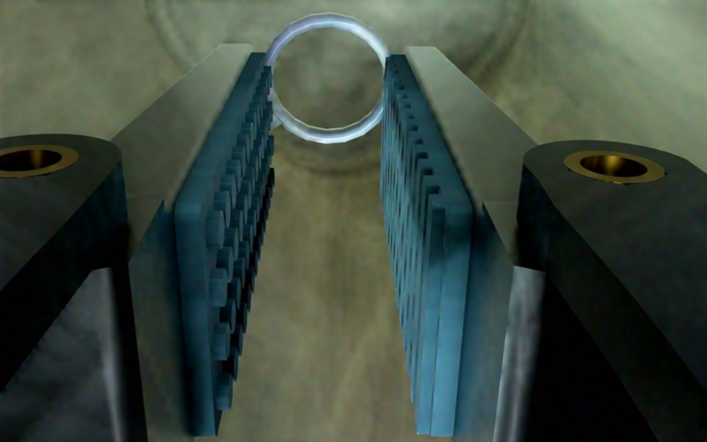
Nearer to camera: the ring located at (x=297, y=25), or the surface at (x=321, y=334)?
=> The nearer one is the ring located at (x=297, y=25).
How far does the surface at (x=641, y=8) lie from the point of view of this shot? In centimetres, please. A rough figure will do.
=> That's 14 cm.
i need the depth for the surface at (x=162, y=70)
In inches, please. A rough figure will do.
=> Somewhere near 8 in.
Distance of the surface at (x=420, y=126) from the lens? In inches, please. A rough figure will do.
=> The depth is 3 in.
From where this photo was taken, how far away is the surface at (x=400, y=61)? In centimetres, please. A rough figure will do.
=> Approximately 11 cm.
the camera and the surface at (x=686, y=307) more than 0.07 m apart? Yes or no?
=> No
